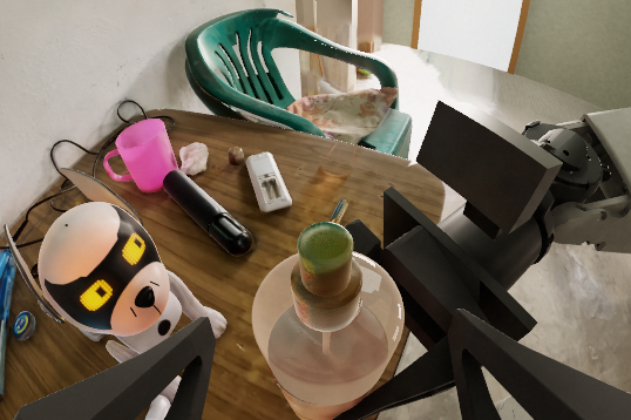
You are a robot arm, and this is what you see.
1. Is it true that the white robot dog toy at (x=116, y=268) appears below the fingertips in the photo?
no
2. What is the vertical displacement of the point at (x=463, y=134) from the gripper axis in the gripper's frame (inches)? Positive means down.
-2.7
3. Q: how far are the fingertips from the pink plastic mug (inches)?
16.8
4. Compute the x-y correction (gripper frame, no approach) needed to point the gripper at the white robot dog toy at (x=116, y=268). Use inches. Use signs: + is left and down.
[5.1, 0.7]
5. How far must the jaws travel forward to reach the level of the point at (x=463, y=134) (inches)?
0.5
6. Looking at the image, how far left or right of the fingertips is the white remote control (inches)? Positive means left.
3.4
